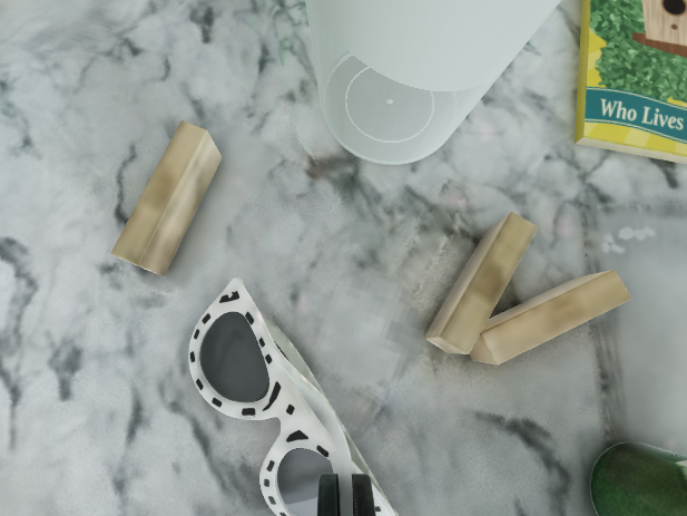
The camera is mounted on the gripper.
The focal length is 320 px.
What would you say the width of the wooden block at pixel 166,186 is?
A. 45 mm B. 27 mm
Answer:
B
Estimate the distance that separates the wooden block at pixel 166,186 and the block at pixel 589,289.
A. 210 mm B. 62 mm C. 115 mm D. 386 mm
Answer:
A
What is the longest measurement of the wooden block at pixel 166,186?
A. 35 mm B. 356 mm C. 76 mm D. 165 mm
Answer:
C
